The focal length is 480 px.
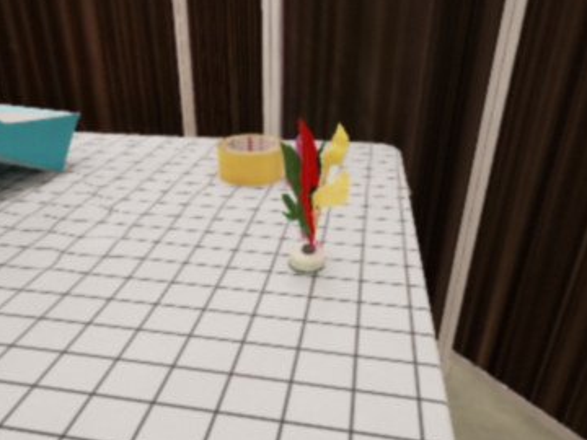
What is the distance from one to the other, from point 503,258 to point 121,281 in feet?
3.05

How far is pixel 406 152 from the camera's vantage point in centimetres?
108.0

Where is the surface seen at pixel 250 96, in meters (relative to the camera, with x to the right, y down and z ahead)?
(-0.097, -0.273, 1.059)

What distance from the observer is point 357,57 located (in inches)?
38.09

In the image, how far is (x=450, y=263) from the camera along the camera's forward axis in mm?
1242

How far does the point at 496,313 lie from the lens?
1.18m

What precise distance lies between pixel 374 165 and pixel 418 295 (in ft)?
1.25

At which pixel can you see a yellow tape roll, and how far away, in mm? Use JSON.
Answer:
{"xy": [235, 170], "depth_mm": 709}

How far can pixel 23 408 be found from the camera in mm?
334

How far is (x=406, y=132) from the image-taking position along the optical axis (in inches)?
41.72

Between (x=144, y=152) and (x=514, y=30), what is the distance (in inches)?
30.21

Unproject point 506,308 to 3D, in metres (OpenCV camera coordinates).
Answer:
(0.510, 0.214, 1.156)

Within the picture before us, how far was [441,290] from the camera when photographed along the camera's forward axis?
50.34 inches

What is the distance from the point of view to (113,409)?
335mm

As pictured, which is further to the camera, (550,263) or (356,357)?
(550,263)

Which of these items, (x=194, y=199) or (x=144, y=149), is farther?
(x=144, y=149)

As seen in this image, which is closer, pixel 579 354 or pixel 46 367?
pixel 46 367

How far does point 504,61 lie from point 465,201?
0.33 meters
